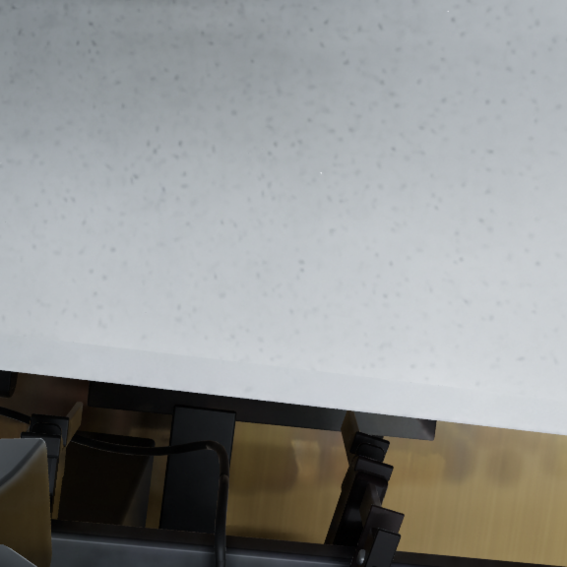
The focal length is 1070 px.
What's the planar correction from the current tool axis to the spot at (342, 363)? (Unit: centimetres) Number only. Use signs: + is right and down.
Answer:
(0.4, 7.4)
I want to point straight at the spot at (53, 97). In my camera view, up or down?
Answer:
up
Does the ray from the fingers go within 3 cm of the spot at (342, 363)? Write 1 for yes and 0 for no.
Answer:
0
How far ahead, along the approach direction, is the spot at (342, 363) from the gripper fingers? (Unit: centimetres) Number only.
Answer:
39.7
